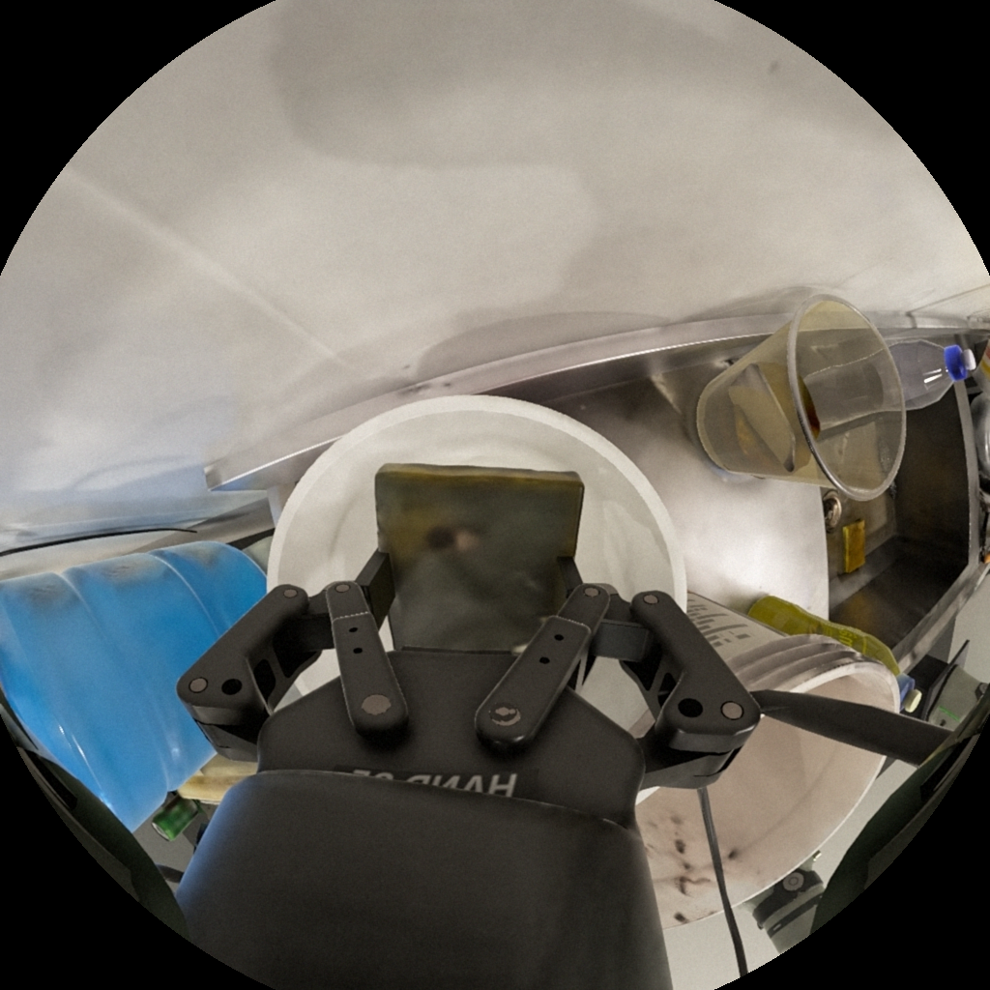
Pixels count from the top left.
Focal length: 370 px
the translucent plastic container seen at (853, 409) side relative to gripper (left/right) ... right
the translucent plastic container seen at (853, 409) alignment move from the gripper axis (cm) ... 31.0 to the right; 8.3 up
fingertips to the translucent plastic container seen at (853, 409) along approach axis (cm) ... 7.6
